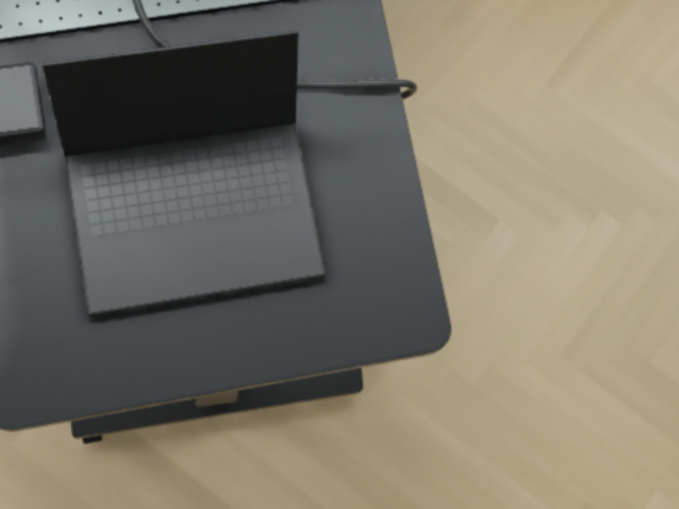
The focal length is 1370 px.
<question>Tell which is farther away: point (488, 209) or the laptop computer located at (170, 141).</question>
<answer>point (488, 209)</answer>
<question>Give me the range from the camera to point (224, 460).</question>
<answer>around 2.72 m</answer>
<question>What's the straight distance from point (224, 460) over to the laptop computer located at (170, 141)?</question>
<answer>around 0.86 m</answer>
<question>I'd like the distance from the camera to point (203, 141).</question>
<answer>around 2.10 m</answer>
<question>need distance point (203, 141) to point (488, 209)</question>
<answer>around 0.97 m</answer>
